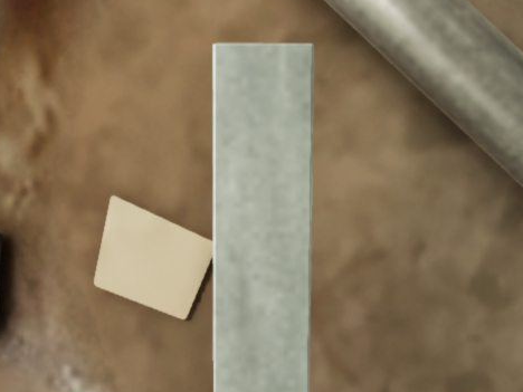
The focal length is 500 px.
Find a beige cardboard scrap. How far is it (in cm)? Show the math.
Location: (130, 247)
Opposite edges: (101, 239), (202, 279)
Size in pixels = √((202 − 101)² + (279 − 239)²) = 109 px
True size ≈ 4.1 cm
Distance from the camera = focal length × true size / size in pixels = 500 × 4.1 / 109 = 18.8 cm
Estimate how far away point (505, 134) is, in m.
0.151
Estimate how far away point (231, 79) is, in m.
0.120
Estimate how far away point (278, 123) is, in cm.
12.1
